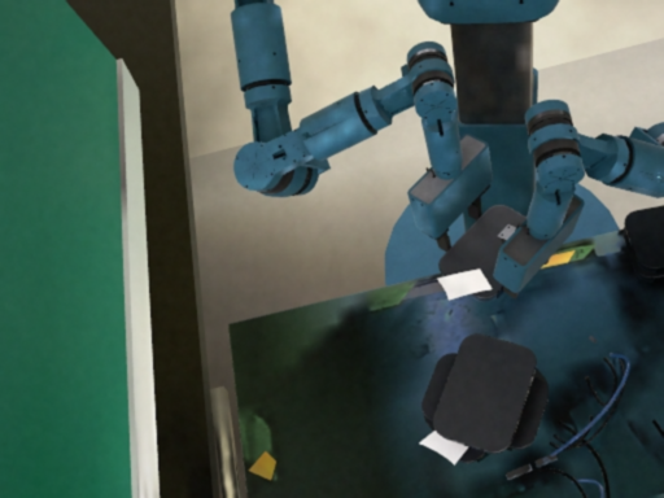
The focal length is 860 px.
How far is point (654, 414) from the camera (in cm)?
124.8
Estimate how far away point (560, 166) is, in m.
1.03
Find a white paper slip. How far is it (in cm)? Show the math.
Pixel: (457, 287)
Endpoints: (444, 289), (486, 278)
Size in pixels = sqrt((486 - 444)^2 + (289 - 278)^2) = 43 px
True size ≈ 6.7 cm
Depth = focal length * true size / size in pixels = 860 * 6.7 / 43 = 134.0 cm
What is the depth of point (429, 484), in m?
1.25
